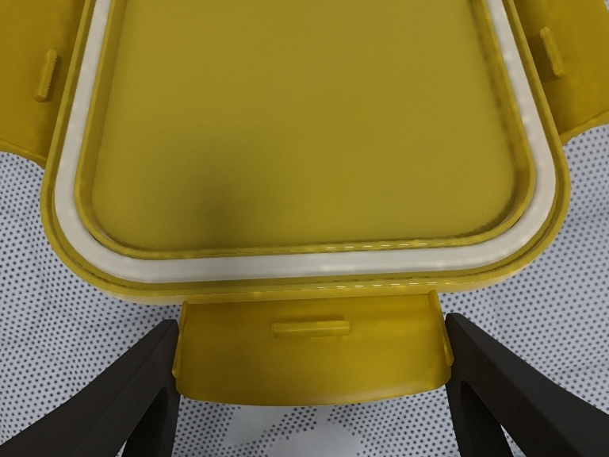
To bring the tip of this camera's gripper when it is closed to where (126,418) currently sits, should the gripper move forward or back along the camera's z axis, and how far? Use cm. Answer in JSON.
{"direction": "back", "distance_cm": 3.3}

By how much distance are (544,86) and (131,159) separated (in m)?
0.12

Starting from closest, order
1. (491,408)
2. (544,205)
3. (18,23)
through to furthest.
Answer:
1. (491,408)
2. (544,205)
3. (18,23)

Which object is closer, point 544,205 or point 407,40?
point 544,205

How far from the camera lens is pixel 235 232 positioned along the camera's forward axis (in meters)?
0.12

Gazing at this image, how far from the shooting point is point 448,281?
0.11 meters

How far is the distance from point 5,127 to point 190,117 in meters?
0.05

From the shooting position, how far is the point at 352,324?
111 millimetres

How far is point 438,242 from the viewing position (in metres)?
0.12

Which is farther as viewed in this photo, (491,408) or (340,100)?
(340,100)

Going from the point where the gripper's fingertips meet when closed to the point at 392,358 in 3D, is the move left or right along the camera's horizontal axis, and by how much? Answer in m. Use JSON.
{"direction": "right", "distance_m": 0.018}

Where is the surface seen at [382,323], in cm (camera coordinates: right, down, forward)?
(1.8, 2.2, 11.1)

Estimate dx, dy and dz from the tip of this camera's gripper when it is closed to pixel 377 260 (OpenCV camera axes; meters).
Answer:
(0.016, -0.018, 0.002)

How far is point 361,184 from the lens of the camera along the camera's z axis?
13.1 centimetres

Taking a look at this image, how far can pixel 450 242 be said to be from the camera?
115mm

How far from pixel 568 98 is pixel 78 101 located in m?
0.14

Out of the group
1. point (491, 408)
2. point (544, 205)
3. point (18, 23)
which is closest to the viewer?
point (491, 408)

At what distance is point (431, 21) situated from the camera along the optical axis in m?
0.16

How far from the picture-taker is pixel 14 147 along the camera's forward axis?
12.6cm

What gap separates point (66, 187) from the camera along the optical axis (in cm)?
12.5

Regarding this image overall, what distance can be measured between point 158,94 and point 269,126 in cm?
3.7

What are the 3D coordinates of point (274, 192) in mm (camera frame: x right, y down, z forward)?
(-8, -10, 130)

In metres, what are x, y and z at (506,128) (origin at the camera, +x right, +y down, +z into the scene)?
(0.059, -0.029, 0.136)

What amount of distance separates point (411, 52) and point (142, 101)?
87 millimetres

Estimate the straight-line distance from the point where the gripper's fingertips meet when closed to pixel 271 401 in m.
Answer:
0.02

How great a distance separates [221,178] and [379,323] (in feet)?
0.19
